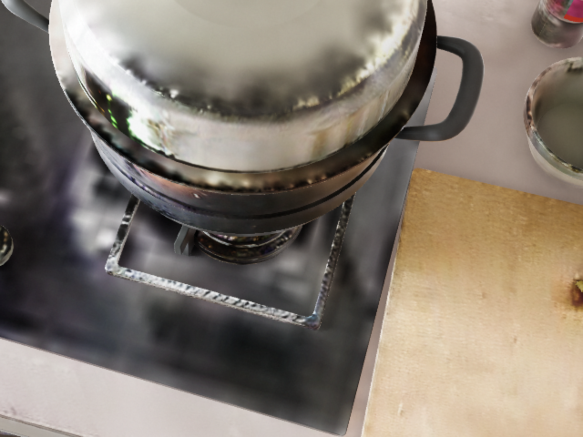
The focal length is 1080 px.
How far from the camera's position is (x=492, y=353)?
1.002m

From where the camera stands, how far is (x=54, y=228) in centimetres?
102.8

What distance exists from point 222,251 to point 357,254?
13.2cm

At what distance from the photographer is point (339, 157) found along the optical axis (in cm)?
83.0

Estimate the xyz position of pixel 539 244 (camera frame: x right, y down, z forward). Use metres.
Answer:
(0.243, 0.025, 1.053)

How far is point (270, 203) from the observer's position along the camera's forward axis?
87.1 cm

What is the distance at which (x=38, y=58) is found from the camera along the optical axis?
110.3cm

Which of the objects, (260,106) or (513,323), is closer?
(260,106)

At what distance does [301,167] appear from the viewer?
82.5 centimetres

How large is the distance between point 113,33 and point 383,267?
0.380 metres

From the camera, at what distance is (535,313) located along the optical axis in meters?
1.022

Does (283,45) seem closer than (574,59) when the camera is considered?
Yes

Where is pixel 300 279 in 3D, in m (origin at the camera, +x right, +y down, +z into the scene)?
(0.008, 0.058, 1.023)

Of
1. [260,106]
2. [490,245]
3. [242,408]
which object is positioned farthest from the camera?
[490,245]

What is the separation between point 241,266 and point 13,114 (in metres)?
0.280

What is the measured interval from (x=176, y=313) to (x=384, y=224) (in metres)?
0.221

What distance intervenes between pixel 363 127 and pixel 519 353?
0.308 metres

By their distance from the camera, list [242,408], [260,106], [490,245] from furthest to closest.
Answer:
1. [490,245]
2. [242,408]
3. [260,106]

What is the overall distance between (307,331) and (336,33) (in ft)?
1.065

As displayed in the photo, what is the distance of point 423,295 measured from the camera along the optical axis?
3.349 feet

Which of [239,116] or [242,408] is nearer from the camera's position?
[239,116]

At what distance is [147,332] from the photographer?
993 mm

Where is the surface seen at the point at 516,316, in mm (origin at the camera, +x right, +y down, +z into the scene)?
(213, 93, 1019)
